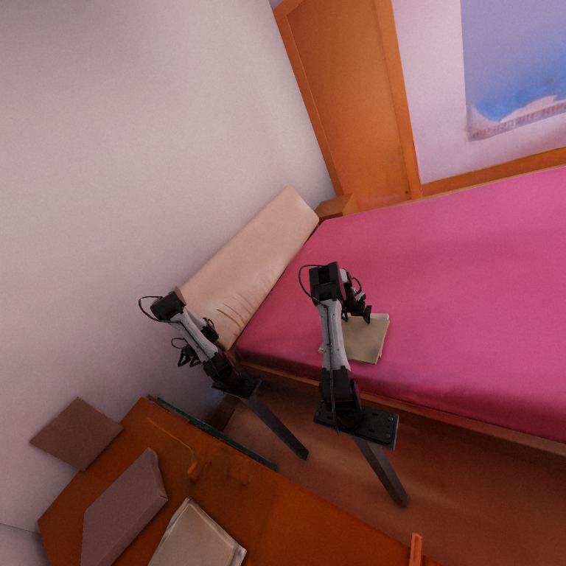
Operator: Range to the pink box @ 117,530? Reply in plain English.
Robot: It's about 697 millimetres away.
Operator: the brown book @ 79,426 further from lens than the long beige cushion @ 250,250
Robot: no
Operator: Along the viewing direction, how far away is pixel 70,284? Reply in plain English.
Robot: Looks like 1029 millimetres.
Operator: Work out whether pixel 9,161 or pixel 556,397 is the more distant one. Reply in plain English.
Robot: Pixel 9,161 is further.
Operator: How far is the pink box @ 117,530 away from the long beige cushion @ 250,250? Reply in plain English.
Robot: Roughly 1406 millimetres.
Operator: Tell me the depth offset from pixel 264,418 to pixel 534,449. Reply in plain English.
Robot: Approximately -302 millimetres.
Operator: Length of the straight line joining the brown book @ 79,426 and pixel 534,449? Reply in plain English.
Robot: 1583 millimetres or so.
